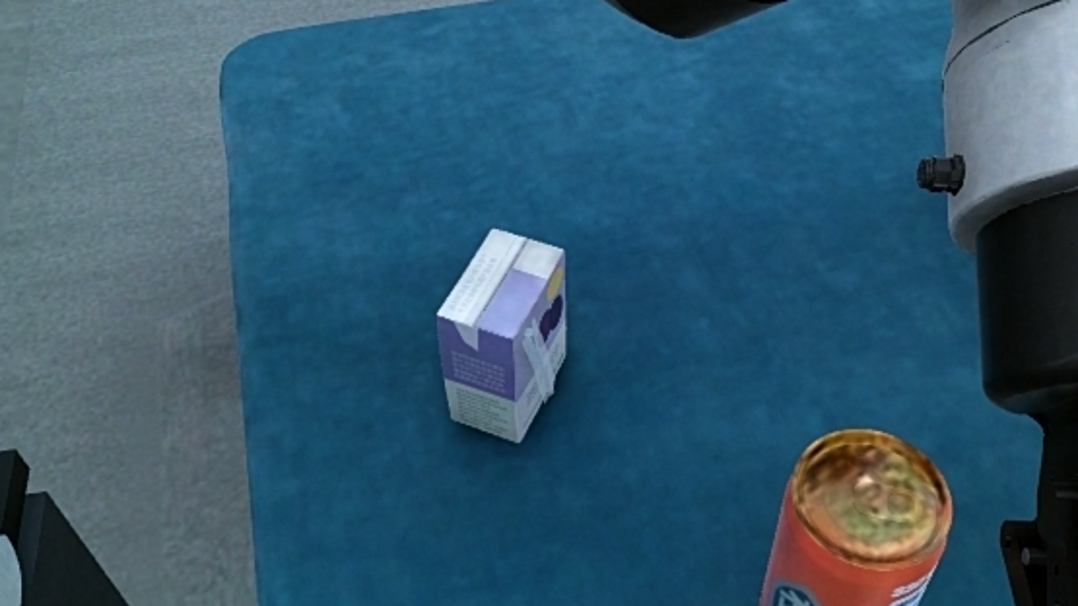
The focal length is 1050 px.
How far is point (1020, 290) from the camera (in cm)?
26.4
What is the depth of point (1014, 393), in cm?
26.9
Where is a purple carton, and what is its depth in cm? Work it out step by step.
Location: (490, 391)
Endpoints: (471, 425), (532, 241)
Size in the image = √((532 − 471)² + (425 − 241)²) = 194 px
Real size ≈ 10.3 cm
Distance from the camera = focal length × real size / size in the image = 1050 × 10.3 / 194 = 55.7 cm
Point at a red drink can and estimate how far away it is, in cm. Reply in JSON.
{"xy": [840, 492], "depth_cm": 36.3}
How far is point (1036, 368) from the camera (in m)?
0.257
